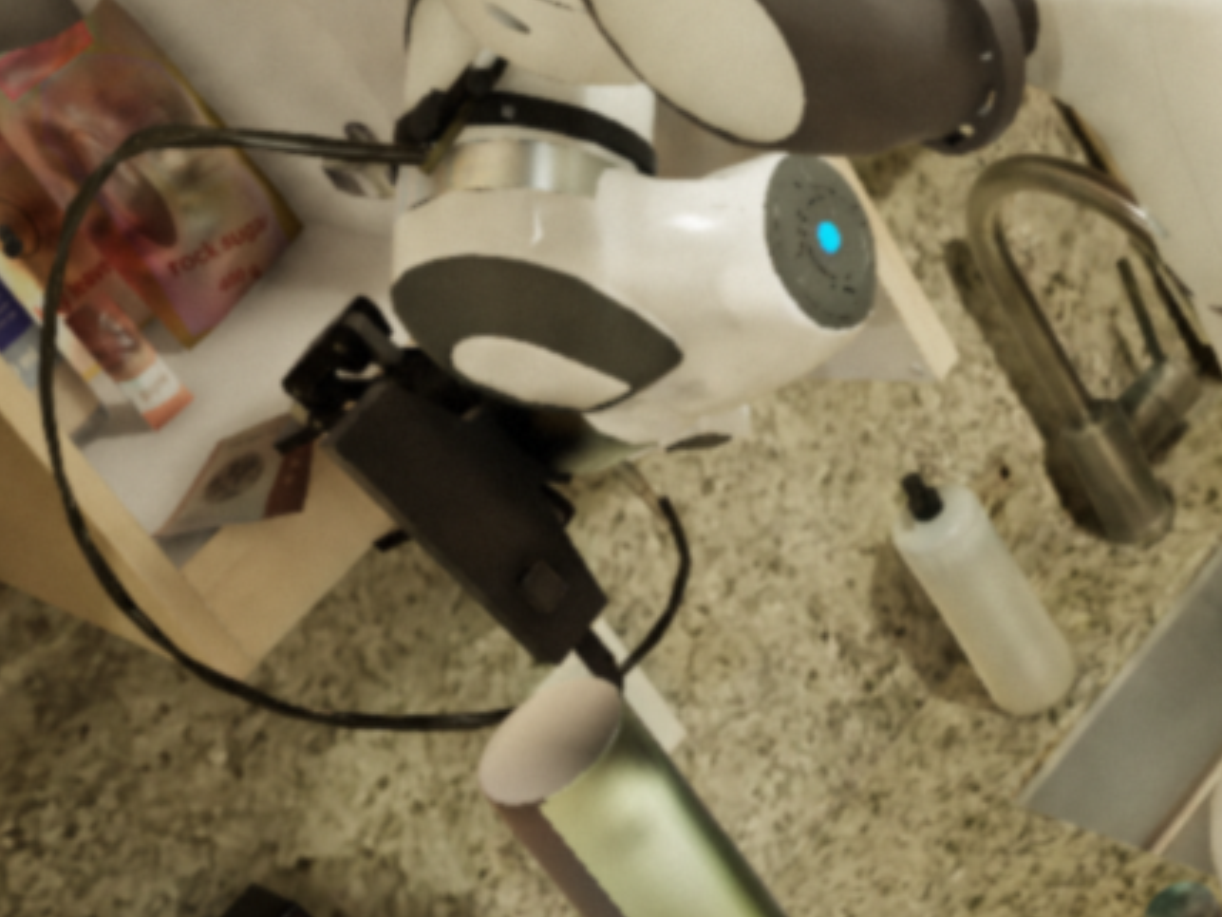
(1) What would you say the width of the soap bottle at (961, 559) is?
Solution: ~0.06 meters
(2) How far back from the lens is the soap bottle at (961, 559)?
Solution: ~1.89 meters
